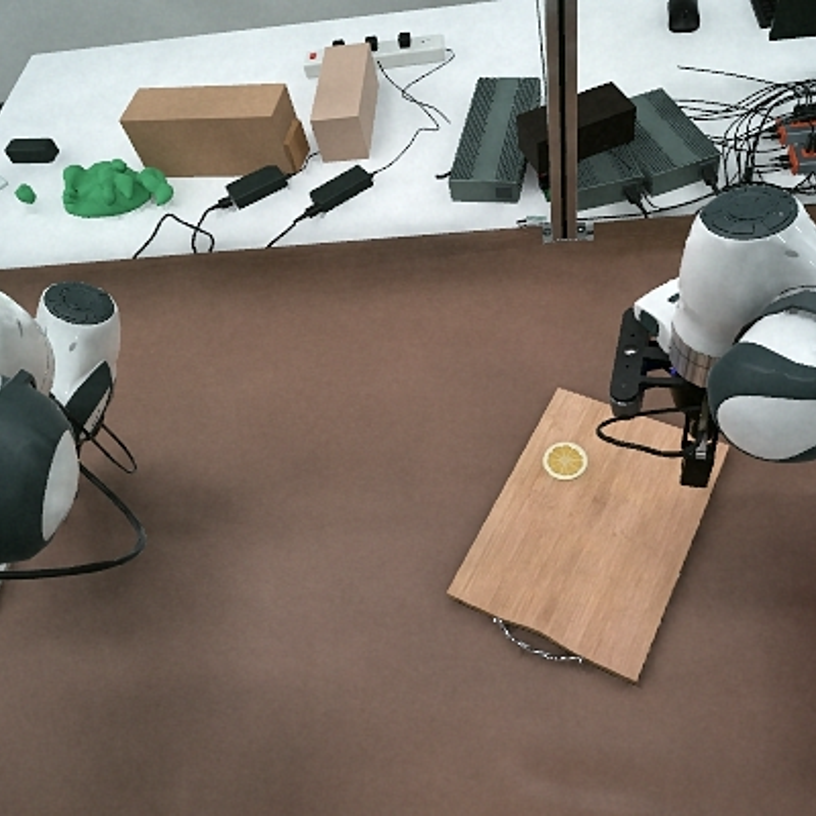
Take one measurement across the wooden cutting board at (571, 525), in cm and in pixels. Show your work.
Actual size ~ 23.8 cm
Opposite edges: (498, 497), (681, 569)
Apparent size = sqrt((681 - 498)**2 + (569 - 497)**2) = 197 px
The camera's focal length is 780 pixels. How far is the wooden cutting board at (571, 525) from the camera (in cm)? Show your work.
Distance = focal length * actual size / apparent size = 780 * 23.8 / 197 = 94.2 cm
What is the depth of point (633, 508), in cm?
97.6
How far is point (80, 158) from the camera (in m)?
1.616
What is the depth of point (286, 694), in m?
0.917
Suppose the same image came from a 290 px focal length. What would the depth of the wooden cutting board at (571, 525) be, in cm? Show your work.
Distance = focal length * actual size / apparent size = 290 * 23.8 / 197 = 35.0 cm
